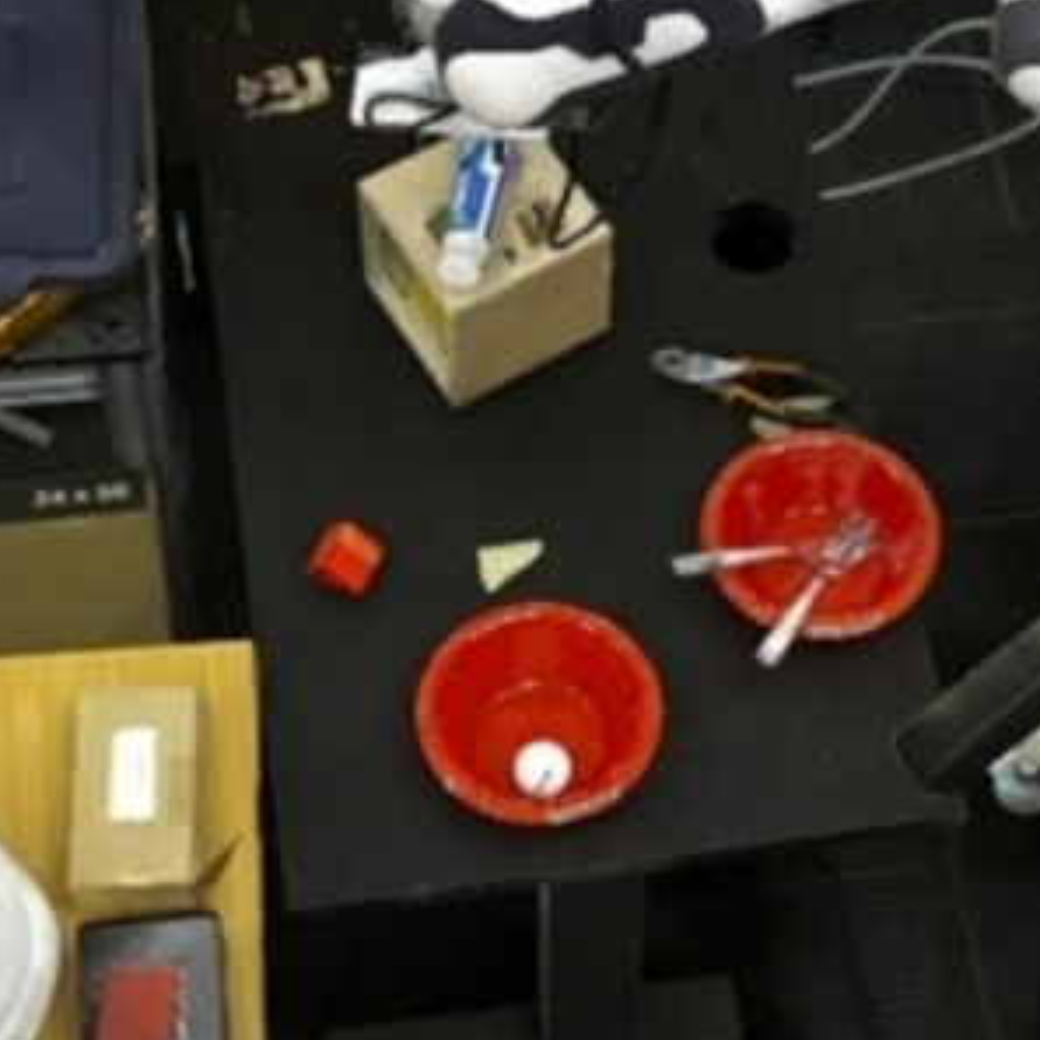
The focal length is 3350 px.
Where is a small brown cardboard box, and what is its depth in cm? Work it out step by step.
Pixel: (155, 856)
Endpoints: (155, 686), (155, 906)
Apparent size = 906 - 686 = 220 px
Physical size ≈ 15.9 cm
Distance from the camera = focal length * physical size / apparent size = 3350 * 15.9 / 220 = 242.1 cm
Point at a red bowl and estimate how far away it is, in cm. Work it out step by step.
Pixel: (530, 660)
Endpoints: (417, 712), (661, 712)
Apparent size = 661 - 417 = 244 px
Physical size ≈ 17.5 cm
Distance from the camera = focal length * physical size / apparent size = 3350 * 17.5 / 244 = 240.3 cm
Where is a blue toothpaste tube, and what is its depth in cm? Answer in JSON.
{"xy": [474, 169], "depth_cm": 251.3}
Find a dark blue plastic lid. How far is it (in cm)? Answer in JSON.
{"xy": [15, 155], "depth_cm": 254.9}
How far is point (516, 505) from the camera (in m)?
2.555
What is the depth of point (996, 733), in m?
1.630
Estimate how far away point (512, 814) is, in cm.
236.2
